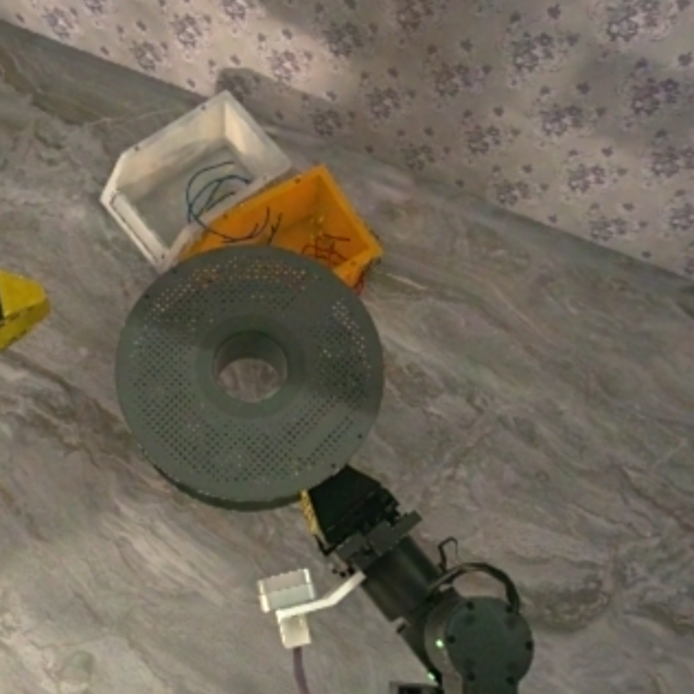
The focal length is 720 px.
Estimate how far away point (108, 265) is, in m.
0.819
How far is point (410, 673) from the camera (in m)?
0.710
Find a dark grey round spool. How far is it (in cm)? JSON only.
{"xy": [270, 436], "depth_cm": 51.7}
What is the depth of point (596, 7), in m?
0.589
